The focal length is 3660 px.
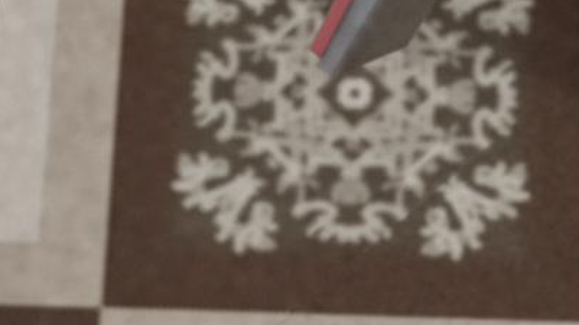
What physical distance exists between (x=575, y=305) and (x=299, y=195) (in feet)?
0.40

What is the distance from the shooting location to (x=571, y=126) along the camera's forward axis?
1.50m

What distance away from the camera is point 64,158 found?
149.7cm

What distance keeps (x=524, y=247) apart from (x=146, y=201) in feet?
0.51

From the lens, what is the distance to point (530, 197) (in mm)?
1484

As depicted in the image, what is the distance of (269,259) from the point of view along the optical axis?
1.48 m

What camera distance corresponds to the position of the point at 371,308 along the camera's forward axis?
146.6cm

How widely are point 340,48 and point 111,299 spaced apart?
2.773 feet

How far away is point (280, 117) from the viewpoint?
1.50m

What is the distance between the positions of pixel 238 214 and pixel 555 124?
135 millimetres

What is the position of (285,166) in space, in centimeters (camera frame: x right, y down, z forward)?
(-0.2, 0.2, 149.3)

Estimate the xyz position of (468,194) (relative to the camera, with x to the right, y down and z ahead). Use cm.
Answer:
(7.3, 1.3, 148.5)

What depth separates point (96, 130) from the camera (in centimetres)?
150.2

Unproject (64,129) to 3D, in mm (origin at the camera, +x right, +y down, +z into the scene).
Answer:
(-92, -14, 1503)

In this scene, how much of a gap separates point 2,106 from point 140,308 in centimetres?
10.8

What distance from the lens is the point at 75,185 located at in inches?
58.75

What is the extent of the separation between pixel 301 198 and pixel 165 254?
0.06 meters

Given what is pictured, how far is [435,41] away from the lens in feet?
4.97
